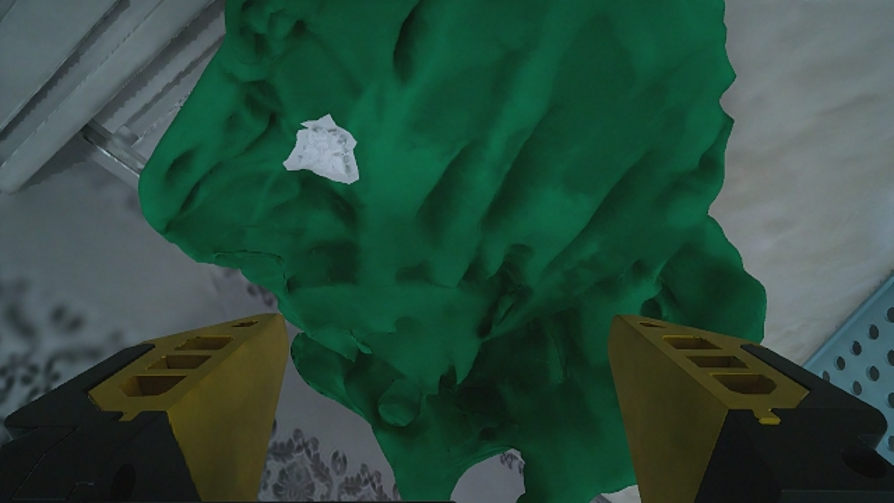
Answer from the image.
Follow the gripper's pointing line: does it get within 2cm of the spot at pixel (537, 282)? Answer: No.
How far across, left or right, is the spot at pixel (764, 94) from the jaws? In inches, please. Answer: About 4.8in right.
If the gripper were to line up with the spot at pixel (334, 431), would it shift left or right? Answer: Left, I think.
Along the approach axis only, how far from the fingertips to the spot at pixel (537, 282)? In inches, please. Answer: 2.7in along the approach axis.
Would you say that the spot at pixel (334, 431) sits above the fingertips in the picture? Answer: No.
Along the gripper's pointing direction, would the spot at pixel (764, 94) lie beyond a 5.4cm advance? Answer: Yes.
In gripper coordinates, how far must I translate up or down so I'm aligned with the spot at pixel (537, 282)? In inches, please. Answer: Move 1.2in down.
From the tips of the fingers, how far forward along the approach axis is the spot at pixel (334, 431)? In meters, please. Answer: Something like 0.124m.
